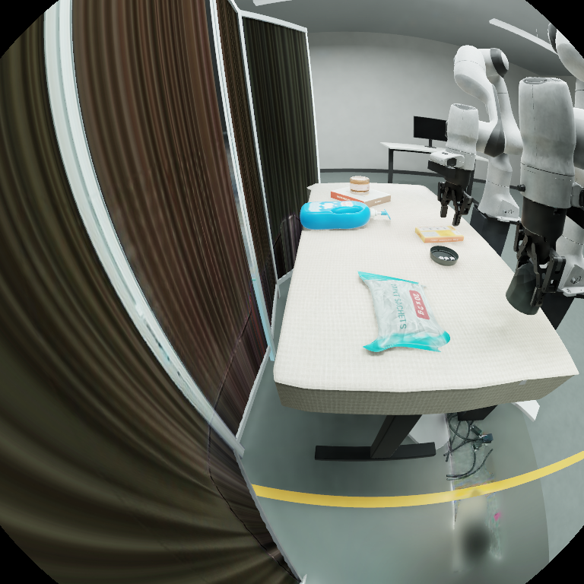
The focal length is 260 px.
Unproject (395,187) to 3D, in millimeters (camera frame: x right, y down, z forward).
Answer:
(521, -529, 1158)

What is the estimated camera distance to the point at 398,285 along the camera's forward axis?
0.486 meters

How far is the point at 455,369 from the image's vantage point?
0.342m

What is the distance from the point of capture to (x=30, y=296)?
0.451 feet

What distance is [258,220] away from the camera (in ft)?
3.841

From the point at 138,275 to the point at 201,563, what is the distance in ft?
1.553

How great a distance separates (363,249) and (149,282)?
20.77 inches

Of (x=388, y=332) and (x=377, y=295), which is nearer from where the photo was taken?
(x=388, y=332)

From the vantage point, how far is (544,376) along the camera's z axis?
0.921 feet

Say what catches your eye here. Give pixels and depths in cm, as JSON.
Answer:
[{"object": "black faceted container", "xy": [521, 288], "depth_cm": 30.0}, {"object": "blue pump bottle", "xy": [346, 214], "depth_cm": 73.5}, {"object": "black dish", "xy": [435, 254], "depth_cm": 61.1}]

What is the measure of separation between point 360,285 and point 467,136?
47.8 centimetres

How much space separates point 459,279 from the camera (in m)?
0.523

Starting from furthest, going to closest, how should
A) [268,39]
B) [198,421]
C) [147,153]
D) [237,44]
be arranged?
[268,39]
[237,44]
[198,421]
[147,153]

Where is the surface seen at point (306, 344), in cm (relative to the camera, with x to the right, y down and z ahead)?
(2.4, 8.9, 42.6)

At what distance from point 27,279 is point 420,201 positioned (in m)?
1.212

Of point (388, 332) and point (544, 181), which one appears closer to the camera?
point (544, 181)

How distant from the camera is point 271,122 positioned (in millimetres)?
1159

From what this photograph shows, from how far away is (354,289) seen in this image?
0.533 meters
